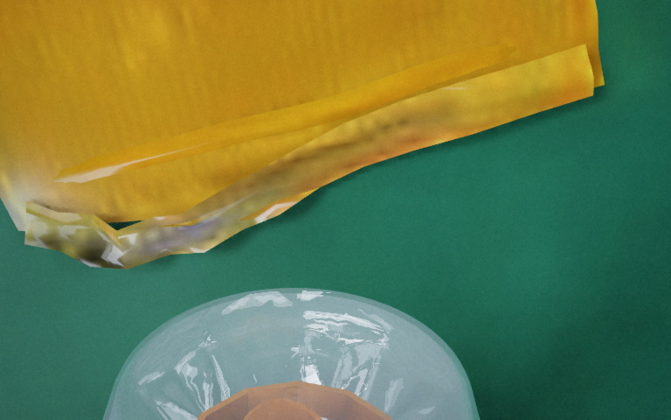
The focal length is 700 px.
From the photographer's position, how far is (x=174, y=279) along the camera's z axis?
150mm

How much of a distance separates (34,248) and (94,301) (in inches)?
0.67

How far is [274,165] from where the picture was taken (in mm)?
135

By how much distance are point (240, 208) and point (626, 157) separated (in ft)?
0.257

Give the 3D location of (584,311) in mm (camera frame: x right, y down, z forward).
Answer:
(56, 23, 157)

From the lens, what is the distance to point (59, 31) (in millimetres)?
127

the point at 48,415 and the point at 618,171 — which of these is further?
the point at 48,415

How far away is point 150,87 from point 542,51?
0.074 meters

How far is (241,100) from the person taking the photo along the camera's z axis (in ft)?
0.438

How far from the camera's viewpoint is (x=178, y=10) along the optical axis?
12.6 cm

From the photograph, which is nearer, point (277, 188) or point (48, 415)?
point (277, 188)

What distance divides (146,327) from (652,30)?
0.393 ft

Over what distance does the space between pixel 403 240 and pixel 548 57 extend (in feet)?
0.153

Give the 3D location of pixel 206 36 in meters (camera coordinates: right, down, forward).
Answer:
(-0.024, -0.032, 0.128)

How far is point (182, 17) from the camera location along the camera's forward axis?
12.7cm

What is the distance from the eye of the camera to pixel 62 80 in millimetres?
131

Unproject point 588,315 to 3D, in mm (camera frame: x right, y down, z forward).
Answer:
(57, 24, 157)

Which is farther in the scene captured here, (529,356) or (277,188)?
(529,356)

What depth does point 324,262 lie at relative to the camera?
5.88 inches

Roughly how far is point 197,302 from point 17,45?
0.205 ft

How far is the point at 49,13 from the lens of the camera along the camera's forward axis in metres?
0.126
